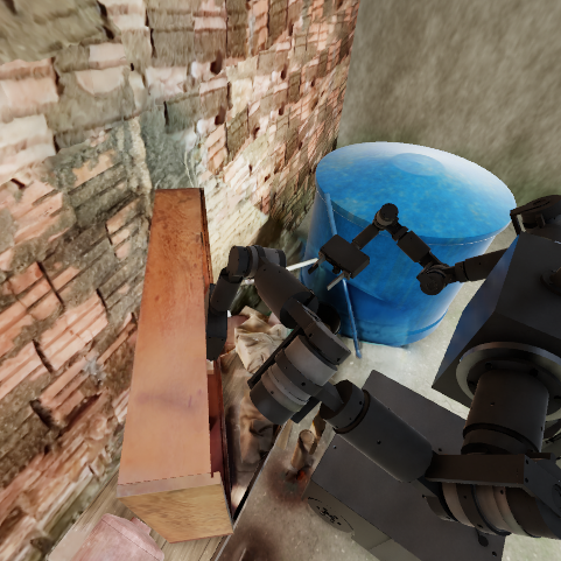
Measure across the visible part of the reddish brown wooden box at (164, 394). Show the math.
Real span ≈ 61.1 cm
Opposite edges: (151, 225), (177, 542)
Span in pixels = √((177 − 151)² + (542 − 225)²) = 318 px
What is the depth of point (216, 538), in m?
0.674
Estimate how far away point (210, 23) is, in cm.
97.5
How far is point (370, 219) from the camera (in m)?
1.425
